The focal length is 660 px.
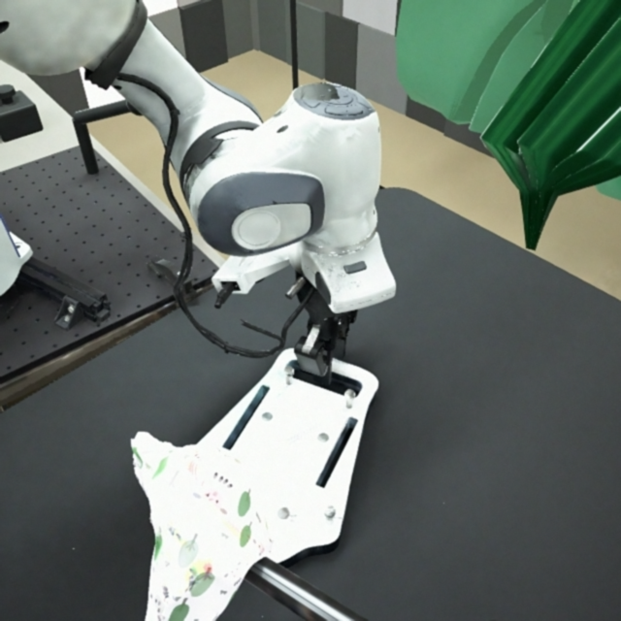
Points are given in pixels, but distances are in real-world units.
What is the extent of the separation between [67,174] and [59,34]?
0.794 metres

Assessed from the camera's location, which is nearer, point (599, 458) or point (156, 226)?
point (599, 458)

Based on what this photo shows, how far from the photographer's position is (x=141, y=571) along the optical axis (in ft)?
2.093

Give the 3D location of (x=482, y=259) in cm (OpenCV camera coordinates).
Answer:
(25.4, -7.5, 96.8)

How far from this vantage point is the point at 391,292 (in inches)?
24.28

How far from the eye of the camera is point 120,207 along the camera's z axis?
3.515 feet

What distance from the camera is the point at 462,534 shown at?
0.662 metres

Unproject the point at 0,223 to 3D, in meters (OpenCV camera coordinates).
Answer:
(-0.405, -0.113, 0.858)

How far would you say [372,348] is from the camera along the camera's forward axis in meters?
0.844

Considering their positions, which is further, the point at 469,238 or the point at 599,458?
the point at 469,238

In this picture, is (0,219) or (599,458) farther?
(0,219)

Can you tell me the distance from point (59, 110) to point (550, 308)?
103.4 cm

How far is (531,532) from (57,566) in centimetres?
47.2

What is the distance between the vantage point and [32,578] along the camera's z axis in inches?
24.97

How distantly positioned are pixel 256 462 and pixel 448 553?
0.216 metres

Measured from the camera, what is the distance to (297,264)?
650mm

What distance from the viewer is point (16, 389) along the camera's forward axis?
833 mm
